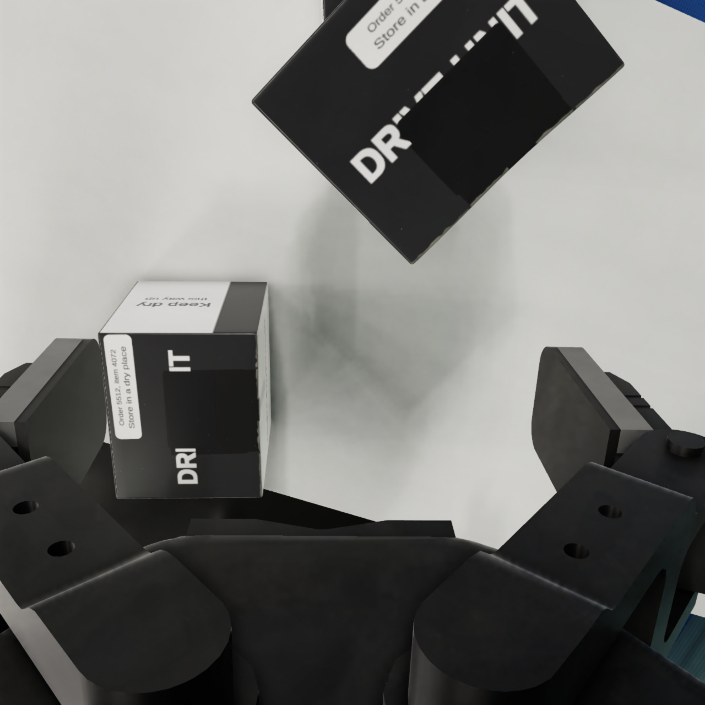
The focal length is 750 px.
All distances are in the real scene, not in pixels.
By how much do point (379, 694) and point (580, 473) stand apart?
0.037 metres

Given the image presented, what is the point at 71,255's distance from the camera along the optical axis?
0.266 metres

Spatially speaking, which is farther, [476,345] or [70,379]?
[476,345]

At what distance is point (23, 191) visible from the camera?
0.256m

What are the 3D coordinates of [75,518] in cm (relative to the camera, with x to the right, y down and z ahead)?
(-2.8, 1.7, 7.6)

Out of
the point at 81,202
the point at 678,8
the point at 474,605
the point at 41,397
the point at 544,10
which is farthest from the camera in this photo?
the point at 678,8

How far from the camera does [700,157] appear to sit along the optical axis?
0.263 m

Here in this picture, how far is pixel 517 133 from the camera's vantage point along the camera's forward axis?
152 mm

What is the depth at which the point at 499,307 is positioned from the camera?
0.280 m

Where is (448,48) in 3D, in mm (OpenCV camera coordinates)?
(18, -59, 145)

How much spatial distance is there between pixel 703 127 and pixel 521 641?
0.816 ft

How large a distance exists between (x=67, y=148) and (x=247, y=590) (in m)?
0.216

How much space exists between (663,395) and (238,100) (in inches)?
7.71

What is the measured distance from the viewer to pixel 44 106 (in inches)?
9.71

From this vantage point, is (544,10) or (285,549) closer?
(285,549)

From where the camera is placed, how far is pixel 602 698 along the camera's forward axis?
65 millimetres

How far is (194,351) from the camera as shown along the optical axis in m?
0.224

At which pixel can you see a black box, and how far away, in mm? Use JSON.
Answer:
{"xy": [156, 395], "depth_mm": 229}
